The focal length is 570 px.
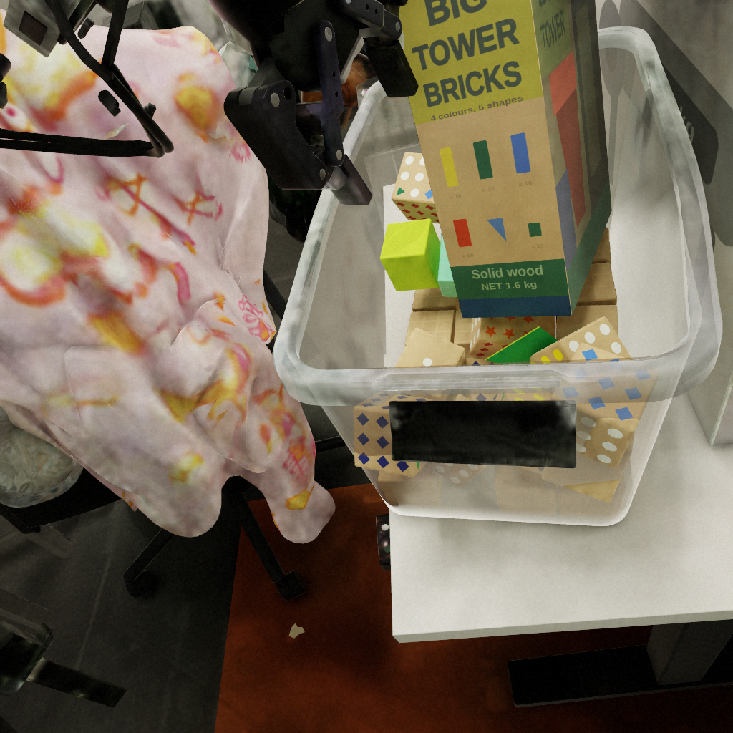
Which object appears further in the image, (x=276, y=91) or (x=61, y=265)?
(x=61, y=265)

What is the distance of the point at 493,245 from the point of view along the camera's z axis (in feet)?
1.528

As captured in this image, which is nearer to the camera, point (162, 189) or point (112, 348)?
point (112, 348)

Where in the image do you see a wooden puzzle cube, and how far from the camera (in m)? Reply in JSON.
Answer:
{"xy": [610, 436], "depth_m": 0.376}

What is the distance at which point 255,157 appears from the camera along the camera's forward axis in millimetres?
556

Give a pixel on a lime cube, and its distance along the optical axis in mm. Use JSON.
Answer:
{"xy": [417, 267], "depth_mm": 615}

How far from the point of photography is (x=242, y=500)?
135.3 cm

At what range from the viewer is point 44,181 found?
0.421 m

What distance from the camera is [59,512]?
903 millimetres

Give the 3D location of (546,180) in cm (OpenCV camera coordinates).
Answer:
(13.2, -13.7, 41.5)

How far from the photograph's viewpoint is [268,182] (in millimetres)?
1479

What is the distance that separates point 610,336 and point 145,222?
0.407 metres

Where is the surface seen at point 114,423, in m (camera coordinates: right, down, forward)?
(-0.213, 0.048, 0.479)

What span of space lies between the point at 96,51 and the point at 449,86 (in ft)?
0.938

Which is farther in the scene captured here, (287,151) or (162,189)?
(162,189)

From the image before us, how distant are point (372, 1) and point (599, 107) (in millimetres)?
334

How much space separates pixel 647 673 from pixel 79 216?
1101 mm

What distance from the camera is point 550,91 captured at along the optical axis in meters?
0.399

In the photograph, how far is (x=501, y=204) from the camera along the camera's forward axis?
0.442m
